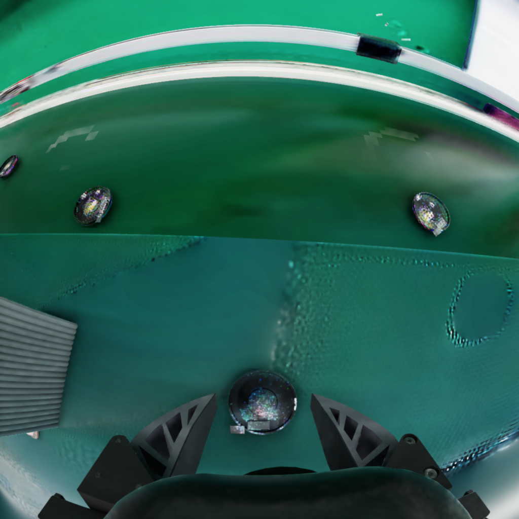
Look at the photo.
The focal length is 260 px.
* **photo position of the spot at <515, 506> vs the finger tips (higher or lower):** lower
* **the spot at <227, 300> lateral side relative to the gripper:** left
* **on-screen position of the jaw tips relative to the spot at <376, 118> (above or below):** below
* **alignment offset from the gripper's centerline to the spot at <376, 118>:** 141 millimeters right, 242 millimeters up
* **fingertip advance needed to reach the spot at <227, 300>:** 53 millimeters
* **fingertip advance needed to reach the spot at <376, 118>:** 163 millimeters
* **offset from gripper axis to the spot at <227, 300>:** 25 millimeters left, 53 millimeters up
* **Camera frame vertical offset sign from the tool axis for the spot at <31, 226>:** up
